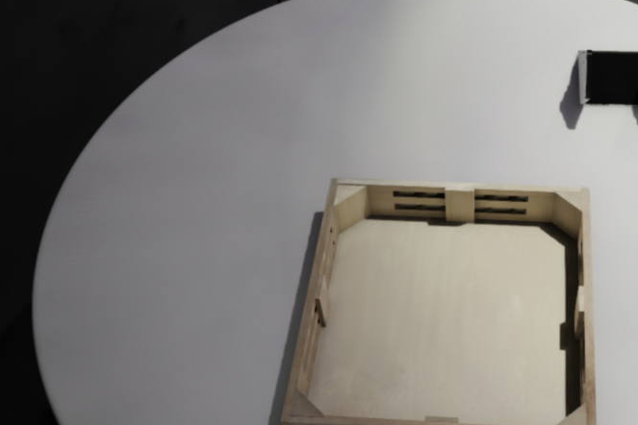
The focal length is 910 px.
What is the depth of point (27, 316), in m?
1.600
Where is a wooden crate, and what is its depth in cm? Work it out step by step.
Position in the image: (400, 295)
Edge pixels: (303, 310), (593, 327)
Size in the image = √((593 − 303)² + (327 − 310)²) = 290 px
Actual size ≈ 28.1 cm
Depth = focal length × actual size / size in the image = 910 × 28.1 / 290 = 88.2 cm
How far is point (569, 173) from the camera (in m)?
1.062
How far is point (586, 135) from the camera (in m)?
1.101
